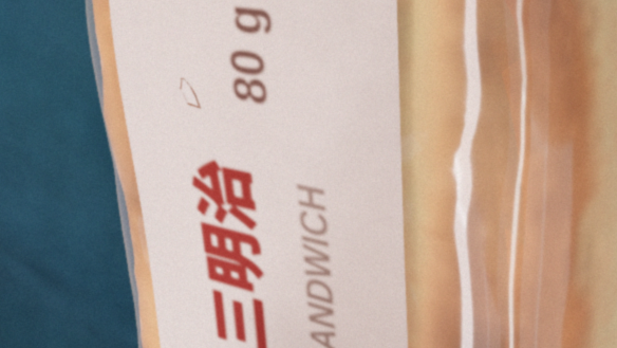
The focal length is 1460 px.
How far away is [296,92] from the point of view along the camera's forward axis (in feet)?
0.579

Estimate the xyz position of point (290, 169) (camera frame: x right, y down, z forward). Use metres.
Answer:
(-0.002, -0.001, 0.182)

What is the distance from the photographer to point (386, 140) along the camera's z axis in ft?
0.561

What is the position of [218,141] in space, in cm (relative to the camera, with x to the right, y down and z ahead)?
(-1.1, -0.4, 18.7)

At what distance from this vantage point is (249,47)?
0.178 m

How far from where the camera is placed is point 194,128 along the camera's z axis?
189mm

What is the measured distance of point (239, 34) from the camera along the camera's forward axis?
0.179 metres

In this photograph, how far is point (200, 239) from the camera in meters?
0.196

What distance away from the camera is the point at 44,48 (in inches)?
10.85

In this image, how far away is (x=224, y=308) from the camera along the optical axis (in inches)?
7.79

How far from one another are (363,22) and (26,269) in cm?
15.2

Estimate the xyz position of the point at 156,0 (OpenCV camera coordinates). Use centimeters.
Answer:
(-1.9, -2.1, 18.5)

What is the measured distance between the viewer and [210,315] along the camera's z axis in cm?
20.0
